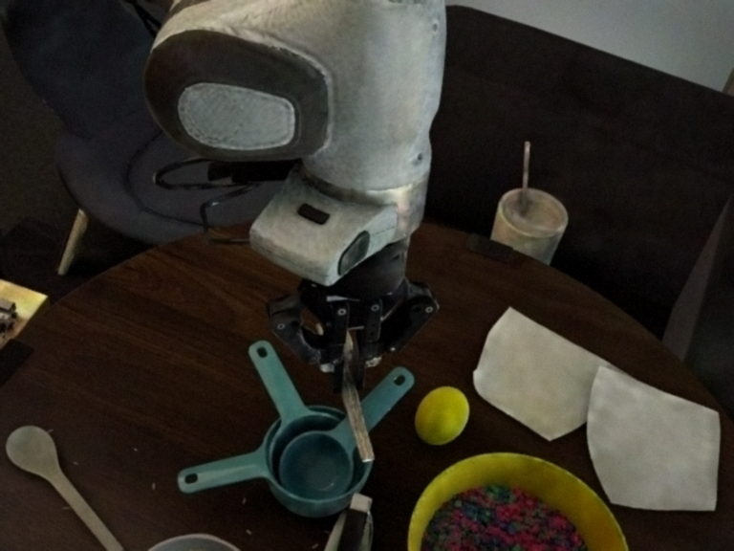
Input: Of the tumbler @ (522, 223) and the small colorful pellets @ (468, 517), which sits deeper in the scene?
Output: the tumbler
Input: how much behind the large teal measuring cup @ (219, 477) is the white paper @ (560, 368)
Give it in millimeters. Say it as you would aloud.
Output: one hundred seventy-seven millimetres
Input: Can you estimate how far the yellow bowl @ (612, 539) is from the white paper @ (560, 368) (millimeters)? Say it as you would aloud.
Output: two hundred fifteen millimetres
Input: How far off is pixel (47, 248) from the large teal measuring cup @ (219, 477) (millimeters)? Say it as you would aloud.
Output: one thousand seven hundred ninety-three millimetres
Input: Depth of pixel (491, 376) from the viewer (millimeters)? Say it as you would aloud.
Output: eight hundred eighty-one millimetres
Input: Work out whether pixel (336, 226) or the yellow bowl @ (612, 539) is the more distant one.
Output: the yellow bowl @ (612, 539)
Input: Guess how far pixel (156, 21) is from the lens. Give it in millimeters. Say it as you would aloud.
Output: six hundred thirty-six millimetres
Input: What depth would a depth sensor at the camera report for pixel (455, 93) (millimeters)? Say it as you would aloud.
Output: one thousand eight hundred thirty-six millimetres
